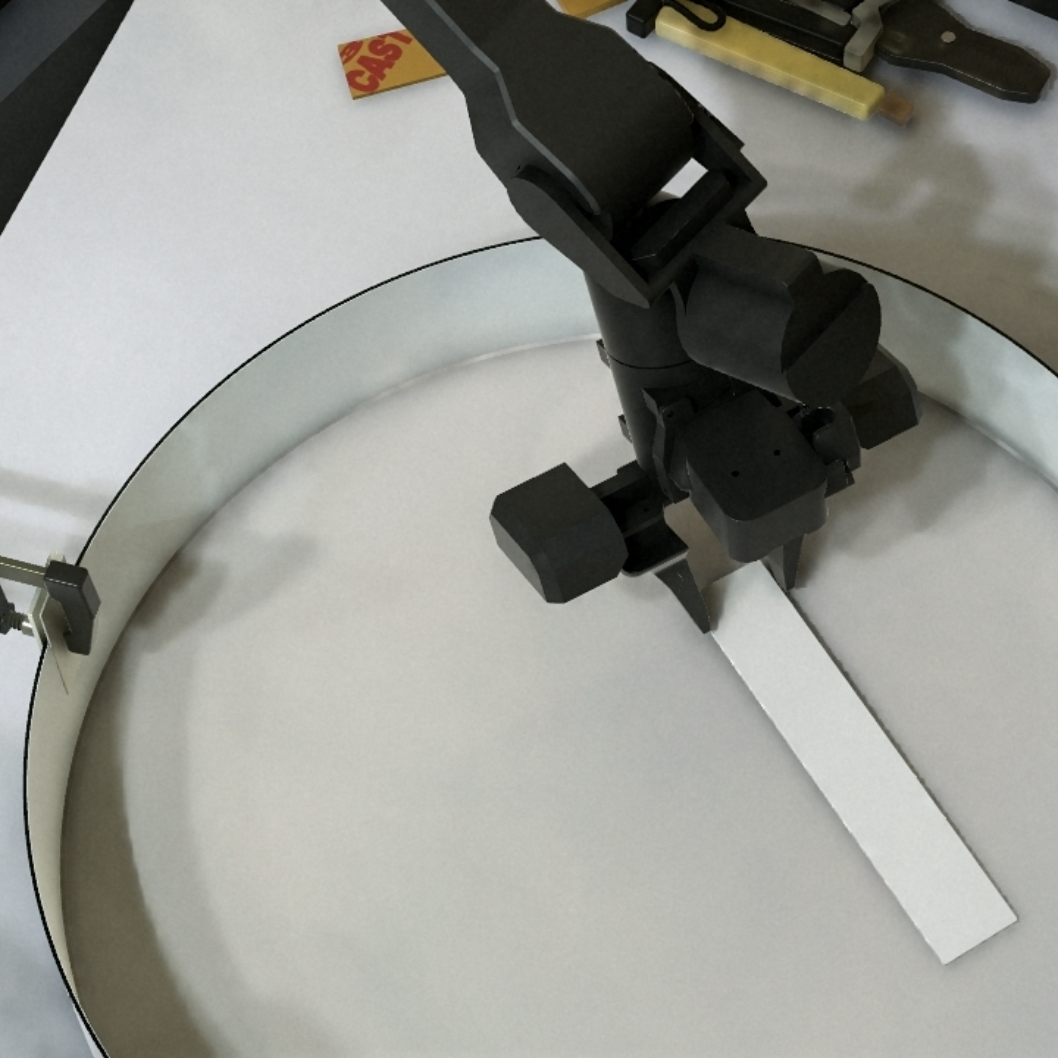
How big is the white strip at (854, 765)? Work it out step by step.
Physical size ≈ 20.6 cm
Edge pixels: (721, 578), (981, 943)
Size in the image = √((981 - 721)² + (943 - 578)²) = 448 px
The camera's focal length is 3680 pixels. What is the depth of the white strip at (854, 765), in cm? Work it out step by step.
Distance = focal length × physical size / size in the image = 3680 × 20.6 / 448 = 169.2 cm
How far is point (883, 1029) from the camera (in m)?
1.55
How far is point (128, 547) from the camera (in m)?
1.61
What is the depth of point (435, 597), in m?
1.65
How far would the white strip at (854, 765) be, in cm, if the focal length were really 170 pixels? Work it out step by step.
Distance = focal length × physical size / size in the image = 170 × 20.6 / 448 = 7.8 cm
